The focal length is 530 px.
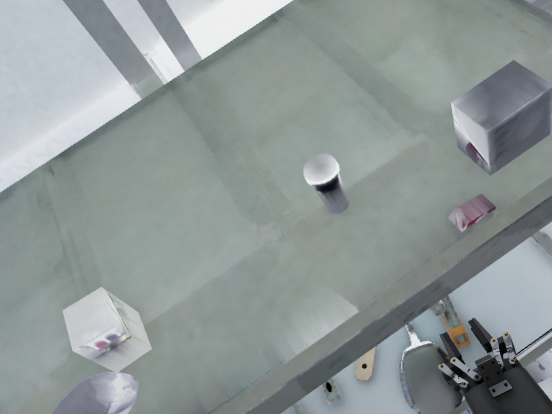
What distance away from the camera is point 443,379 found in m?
0.825

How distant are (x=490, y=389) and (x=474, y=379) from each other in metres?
0.032

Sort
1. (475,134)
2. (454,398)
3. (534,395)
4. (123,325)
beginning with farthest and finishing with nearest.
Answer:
1. (454,398)
2. (534,395)
3. (123,325)
4. (475,134)

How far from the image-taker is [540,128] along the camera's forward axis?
1.664 ft

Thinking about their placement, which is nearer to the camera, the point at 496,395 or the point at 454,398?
the point at 496,395

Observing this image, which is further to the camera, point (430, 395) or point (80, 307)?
point (430, 395)

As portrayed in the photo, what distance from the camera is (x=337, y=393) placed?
0.867m

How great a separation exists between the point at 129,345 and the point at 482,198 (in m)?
0.375

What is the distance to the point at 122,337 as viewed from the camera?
1.720ft

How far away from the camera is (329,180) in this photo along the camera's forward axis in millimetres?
514

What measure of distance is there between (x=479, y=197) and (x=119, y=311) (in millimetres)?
372

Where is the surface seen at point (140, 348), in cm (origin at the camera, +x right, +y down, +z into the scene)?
(-13.6, 14.3, 54.8)

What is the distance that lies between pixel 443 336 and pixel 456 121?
0.431 metres

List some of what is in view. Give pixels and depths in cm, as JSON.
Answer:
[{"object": "grey cylinder", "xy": [322, 182], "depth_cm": 51.4}, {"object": "grey carton", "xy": [519, 93], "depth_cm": 47.9}, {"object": "white cube", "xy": [93, 325], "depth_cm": 51.4}, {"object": "pinkish packet", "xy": [460, 218], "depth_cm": 49.9}]

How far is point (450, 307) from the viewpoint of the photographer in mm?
872

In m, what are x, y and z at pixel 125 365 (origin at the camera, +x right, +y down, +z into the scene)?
(-0.153, 0.162, 0.555)

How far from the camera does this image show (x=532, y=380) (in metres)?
0.694

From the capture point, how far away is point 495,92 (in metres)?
0.489
